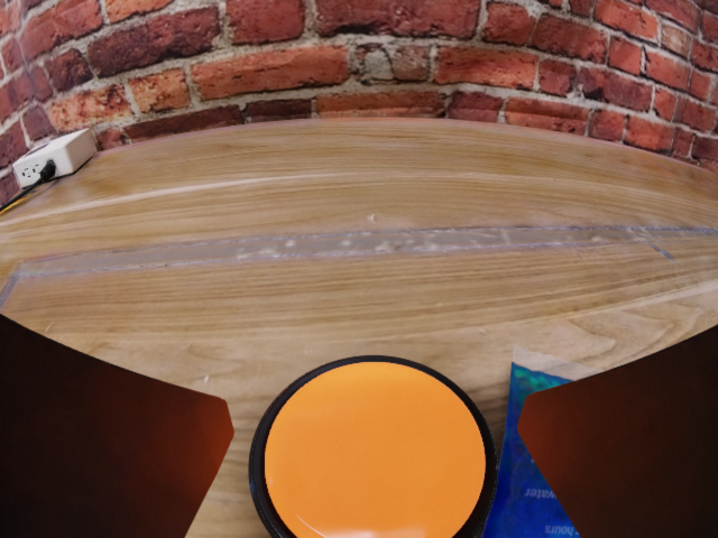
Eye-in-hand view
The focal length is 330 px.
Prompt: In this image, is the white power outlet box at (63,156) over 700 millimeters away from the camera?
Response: no

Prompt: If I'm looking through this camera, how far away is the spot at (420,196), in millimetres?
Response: 266 millimeters

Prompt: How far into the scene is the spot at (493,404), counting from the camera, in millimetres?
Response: 139 millimeters

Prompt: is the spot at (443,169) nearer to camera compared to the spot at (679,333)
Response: no

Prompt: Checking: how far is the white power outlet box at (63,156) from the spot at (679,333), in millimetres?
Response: 684 millimeters

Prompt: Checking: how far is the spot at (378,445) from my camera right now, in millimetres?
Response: 93 millimeters

